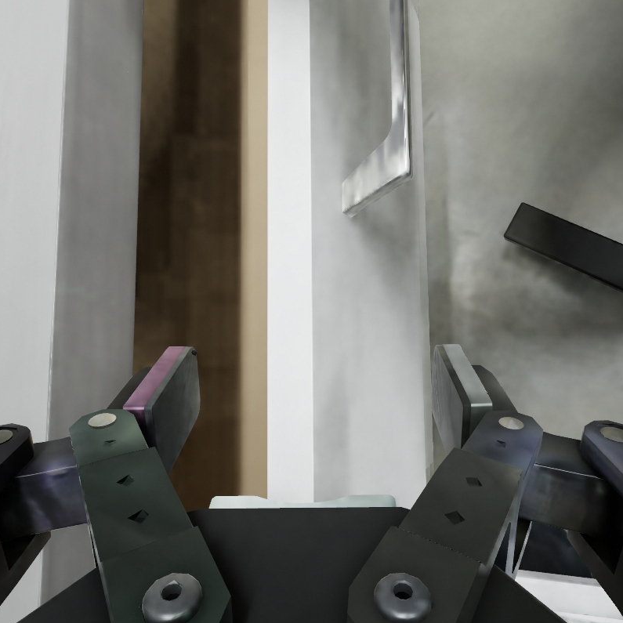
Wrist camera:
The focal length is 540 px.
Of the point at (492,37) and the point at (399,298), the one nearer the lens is the point at (399,298).
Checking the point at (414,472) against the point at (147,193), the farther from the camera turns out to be the point at (147,193).
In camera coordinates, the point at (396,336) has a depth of 0.302 m.
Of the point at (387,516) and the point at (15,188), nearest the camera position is the point at (387,516).
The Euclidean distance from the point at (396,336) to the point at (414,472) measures 0.088 m.
